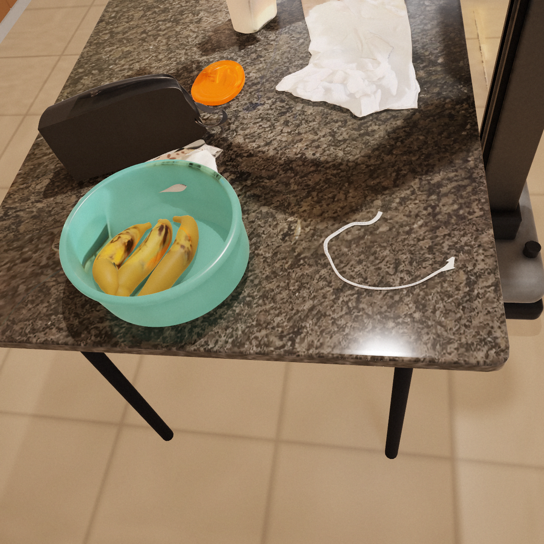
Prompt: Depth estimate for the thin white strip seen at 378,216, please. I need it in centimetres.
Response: It's about 82 cm away.

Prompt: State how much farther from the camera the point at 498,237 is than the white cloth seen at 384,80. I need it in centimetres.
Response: I'd say 46 cm.

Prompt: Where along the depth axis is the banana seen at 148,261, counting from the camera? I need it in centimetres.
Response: The banana seen at 148,261 sits about 79 cm away.

